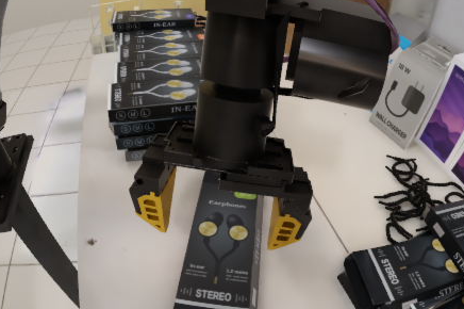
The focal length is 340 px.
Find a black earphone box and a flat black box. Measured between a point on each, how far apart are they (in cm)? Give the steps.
Black earphone box: at (226, 295), depth ≈ 30.5 cm
Flat black box: at (418, 272), depth ≈ 33.1 cm
Offset across the image ≈ 20.8 cm
Depth offset = 33.1 - 30.5 = 2.6 cm
Total distance = √(offset across the image² + depth offset²) = √(20.8² + 2.6²) = 21.0 cm
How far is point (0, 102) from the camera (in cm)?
36.0
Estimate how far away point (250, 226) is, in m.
0.38
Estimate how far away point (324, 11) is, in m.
0.19
